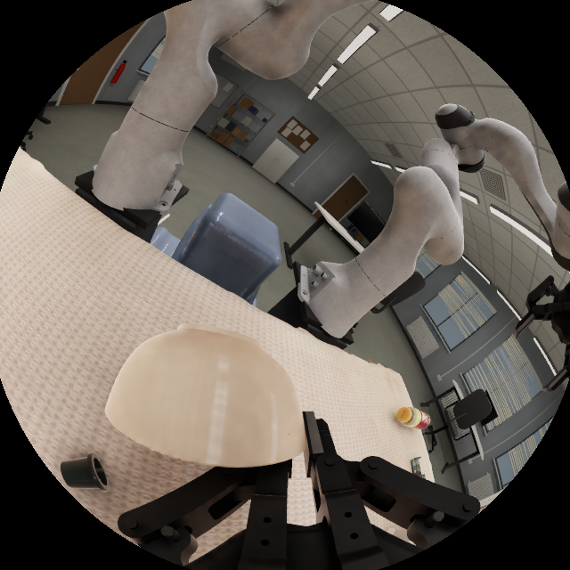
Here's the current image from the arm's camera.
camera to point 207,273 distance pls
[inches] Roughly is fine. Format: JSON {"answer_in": 18}
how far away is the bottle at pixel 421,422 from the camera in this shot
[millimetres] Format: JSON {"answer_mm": 378}
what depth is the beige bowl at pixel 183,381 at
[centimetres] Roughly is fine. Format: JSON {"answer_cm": 6}
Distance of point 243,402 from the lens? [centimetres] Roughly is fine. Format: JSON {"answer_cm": 7}
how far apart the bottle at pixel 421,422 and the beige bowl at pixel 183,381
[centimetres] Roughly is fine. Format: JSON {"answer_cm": 61}
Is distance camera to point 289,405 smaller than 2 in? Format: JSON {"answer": false}
